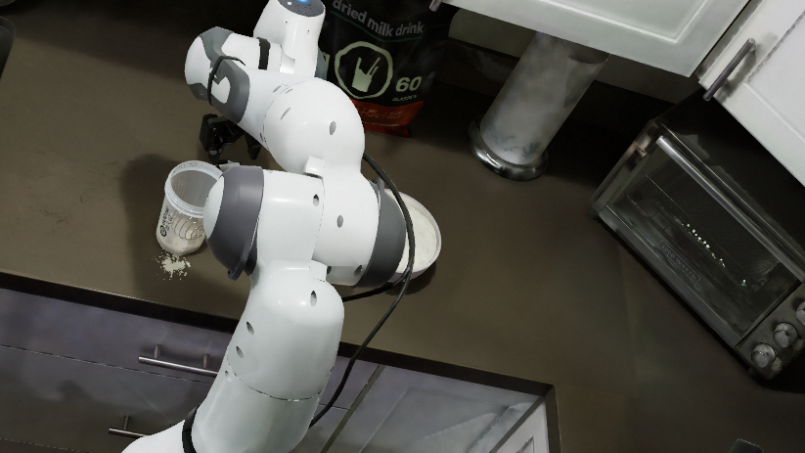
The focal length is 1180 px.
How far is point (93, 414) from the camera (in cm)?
195.7
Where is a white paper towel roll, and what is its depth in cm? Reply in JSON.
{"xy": [532, 106], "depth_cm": 206.9}
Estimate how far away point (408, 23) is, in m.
1.960
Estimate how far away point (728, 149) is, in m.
2.045
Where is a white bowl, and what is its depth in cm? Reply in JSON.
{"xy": [424, 210], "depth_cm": 194.9}
